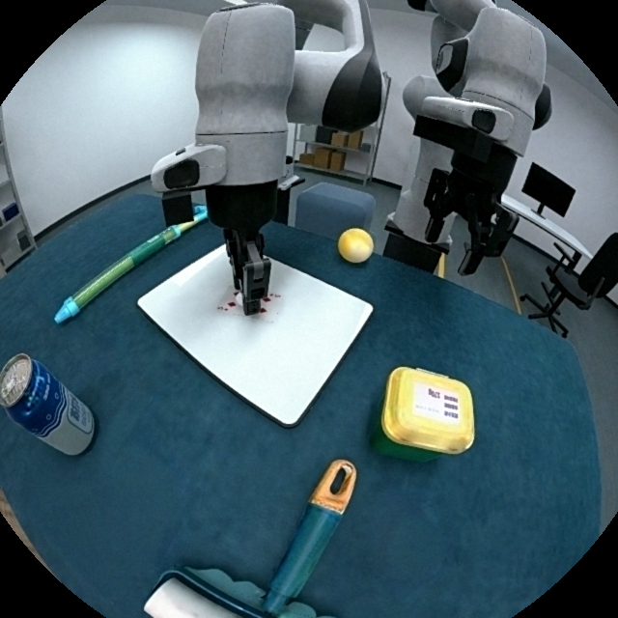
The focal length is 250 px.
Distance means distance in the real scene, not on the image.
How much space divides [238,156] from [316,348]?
224 mm

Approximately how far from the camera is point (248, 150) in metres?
0.174

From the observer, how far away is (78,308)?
28.9cm

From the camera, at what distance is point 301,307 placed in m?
0.353

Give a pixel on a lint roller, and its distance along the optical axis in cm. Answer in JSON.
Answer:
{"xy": [321, 525], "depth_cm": 14.5}

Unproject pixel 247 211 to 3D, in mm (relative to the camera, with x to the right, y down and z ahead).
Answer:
(-57, -90, 220)

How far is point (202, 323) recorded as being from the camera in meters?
0.313

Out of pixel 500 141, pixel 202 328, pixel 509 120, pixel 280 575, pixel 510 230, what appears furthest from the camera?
pixel 202 328

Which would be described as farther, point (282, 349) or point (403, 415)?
point (282, 349)

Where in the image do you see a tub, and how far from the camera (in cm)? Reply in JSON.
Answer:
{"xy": [428, 422], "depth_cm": 17.4}

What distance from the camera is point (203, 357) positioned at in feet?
0.906

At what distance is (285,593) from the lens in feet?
0.329

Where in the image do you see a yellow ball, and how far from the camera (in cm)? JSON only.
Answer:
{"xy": [358, 250], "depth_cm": 41.8}

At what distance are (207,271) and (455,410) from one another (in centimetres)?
38.8

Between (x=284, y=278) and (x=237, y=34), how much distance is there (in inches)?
13.05

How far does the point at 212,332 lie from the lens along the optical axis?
30.4 centimetres

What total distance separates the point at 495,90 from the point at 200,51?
266mm

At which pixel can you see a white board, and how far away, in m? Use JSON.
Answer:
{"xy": [302, 350], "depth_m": 0.302}

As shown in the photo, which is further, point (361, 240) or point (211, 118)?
point (361, 240)

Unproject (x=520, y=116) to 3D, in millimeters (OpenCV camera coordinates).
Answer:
(206, -187, 133)

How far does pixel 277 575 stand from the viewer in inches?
4.50
